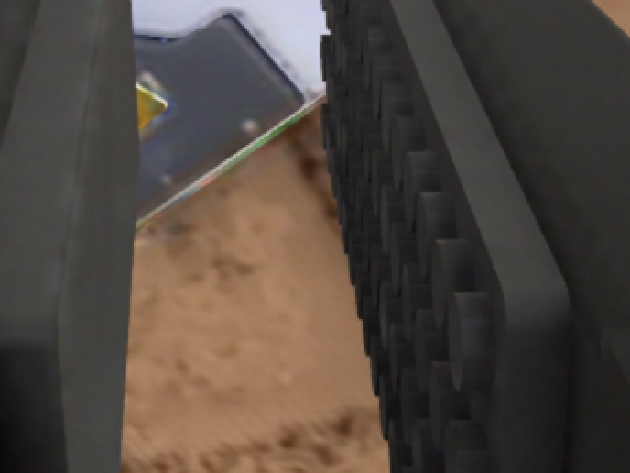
Distance from the surface at (345, 54) to the surface at (24, 393)?
Options: 4.5 centimetres | 19.8 centimetres | 9.4 centimetres
4.5 centimetres
Next: depth of the surface at (391, 340) minus depth of the surface at (24, 393).
Options: 2.3 centimetres | 1.3 centimetres
2.3 centimetres
What's the z-distance of the surface at (2, 160) from the camera?
Options: 12.3 centimetres | 24.8 centimetres | 6.0 centimetres | 50.4 centimetres
6.0 centimetres
What is the distance between the camera and the surface at (414, 230)?
Options: 3.7 centimetres | 6.4 centimetres | 2.2 centimetres
6.4 centimetres
